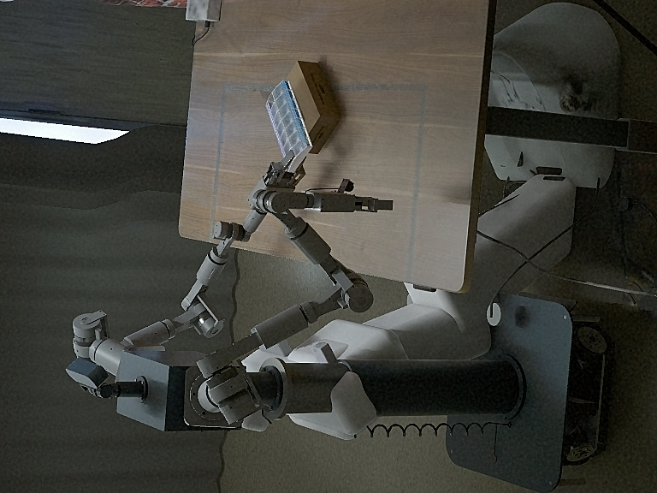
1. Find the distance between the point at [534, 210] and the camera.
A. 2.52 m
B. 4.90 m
B
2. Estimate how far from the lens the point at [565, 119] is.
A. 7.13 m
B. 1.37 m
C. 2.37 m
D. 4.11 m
D
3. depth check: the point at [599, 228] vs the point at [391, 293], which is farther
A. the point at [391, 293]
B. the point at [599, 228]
A
